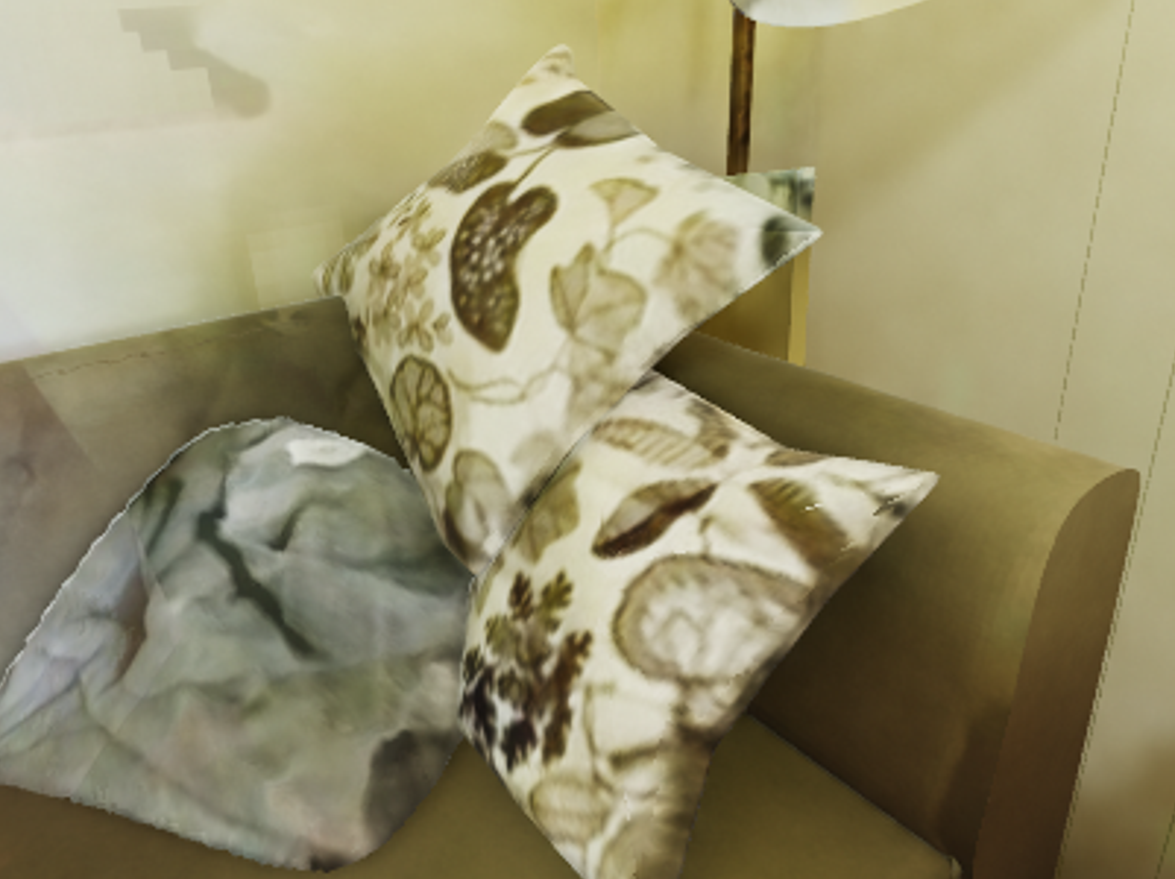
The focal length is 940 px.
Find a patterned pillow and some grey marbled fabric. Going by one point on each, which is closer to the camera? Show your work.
Patterned pillow: at (643, 698), depth: about 64.1 cm
Grey marbled fabric: at (300, 572), depth: about 84.5 cm
Depths: 64.1 < 84.5
Closer: patterned pillow
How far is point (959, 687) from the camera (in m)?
0.631
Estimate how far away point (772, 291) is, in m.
0.887
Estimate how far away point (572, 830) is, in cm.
65.8
